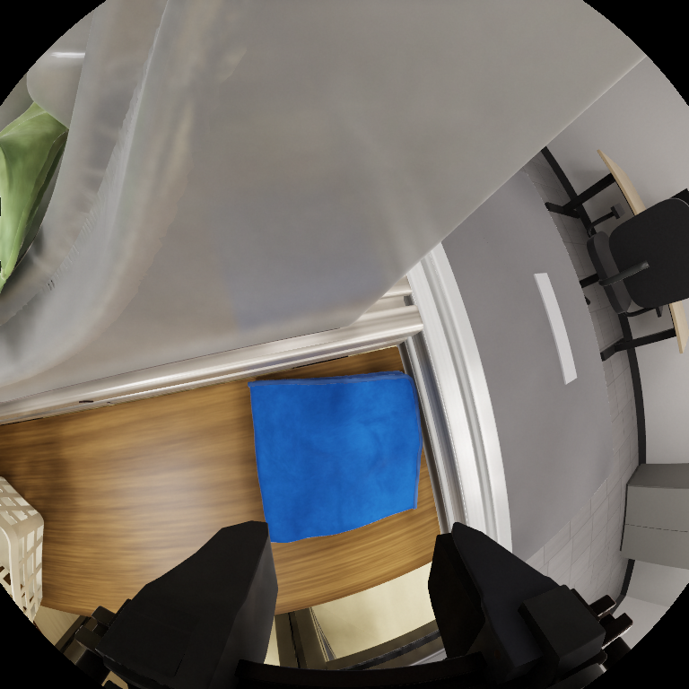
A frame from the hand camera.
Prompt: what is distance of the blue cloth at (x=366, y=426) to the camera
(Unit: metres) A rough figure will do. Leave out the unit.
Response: 0.17

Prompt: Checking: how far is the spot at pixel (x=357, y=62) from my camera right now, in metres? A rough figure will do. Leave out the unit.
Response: 0.02

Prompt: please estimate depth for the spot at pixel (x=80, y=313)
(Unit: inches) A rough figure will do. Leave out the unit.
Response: 2

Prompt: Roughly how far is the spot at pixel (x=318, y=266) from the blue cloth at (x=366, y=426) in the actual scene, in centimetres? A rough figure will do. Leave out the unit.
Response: 13

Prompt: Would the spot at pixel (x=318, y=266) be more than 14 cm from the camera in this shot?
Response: No.

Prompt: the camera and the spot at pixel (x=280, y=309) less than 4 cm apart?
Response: No.

